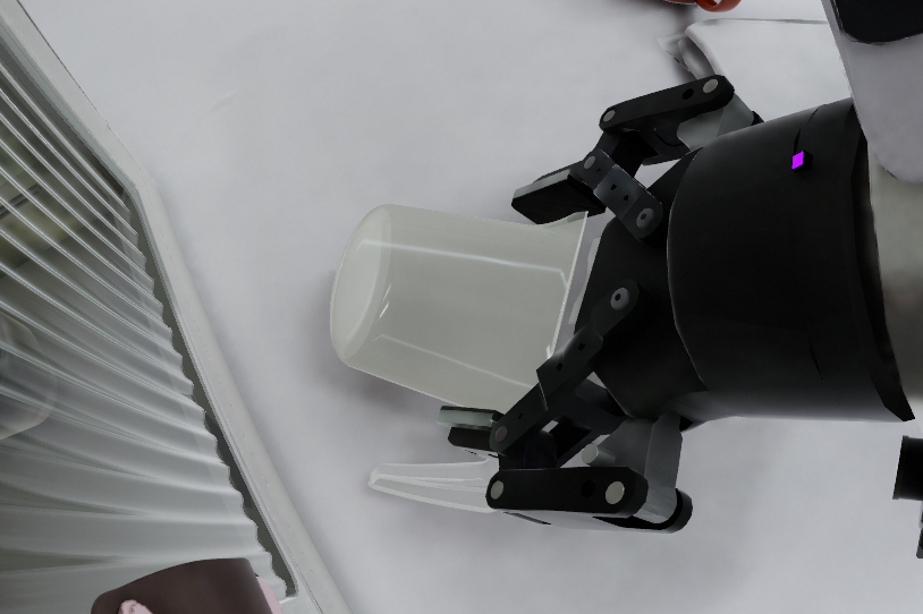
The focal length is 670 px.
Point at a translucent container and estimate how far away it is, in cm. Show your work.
Pixel: (463, 310)
Edge pixels: (339, 264), (562, 317)
Span in the image = √((562 - 339)² + (317 - 264)²) = 229 px
Real span ≈ 8.2 cm
Distance from the camera = focal length · real span / span in the image = 670 · 8.2 / 229 = 24.0 cm
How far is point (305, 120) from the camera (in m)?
0.33
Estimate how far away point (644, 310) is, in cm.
17.4
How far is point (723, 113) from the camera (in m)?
0.19
